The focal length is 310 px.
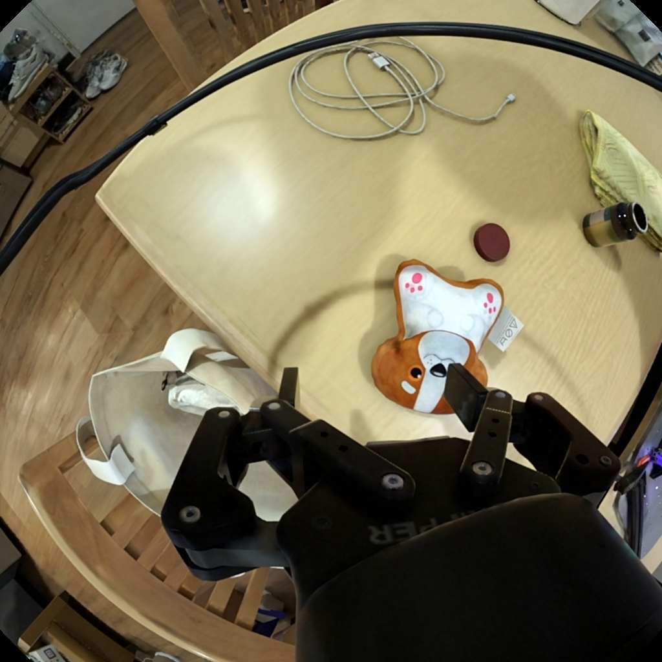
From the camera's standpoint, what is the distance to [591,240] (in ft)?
0.911

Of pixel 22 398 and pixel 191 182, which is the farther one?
pixel 22 398

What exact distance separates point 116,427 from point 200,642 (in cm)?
29.0

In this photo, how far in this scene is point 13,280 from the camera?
3.287 ft

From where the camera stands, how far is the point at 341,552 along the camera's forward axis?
5.5 centimetres

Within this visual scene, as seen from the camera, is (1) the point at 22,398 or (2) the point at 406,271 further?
(1) the point at 22,398

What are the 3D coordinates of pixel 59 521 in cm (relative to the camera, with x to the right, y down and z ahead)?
(-30.5, 21.4, 19.9)

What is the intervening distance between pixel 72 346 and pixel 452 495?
1528 mm

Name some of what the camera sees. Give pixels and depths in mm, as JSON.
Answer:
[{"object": "trainer", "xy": [118, 64], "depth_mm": 903}, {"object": "dark shoe", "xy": [66, 118], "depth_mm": 881}, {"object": "dark maroon bottle cap", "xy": [494, 249], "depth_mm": 274}, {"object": "white charging cable", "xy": [377, 60], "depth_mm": 264}]

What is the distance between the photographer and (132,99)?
97.7 centimetres

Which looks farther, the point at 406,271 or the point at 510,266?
the point at 510,266

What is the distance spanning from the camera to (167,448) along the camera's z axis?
1.170 feet

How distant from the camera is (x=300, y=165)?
27.8cm

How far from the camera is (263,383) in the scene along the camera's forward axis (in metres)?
0.332

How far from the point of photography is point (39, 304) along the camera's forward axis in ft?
3.331

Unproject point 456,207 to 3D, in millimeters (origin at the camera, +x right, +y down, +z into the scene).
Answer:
(131, -129, 283)

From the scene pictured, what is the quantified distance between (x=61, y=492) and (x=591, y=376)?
26.47 inches

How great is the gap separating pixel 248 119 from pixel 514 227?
0.317 meters
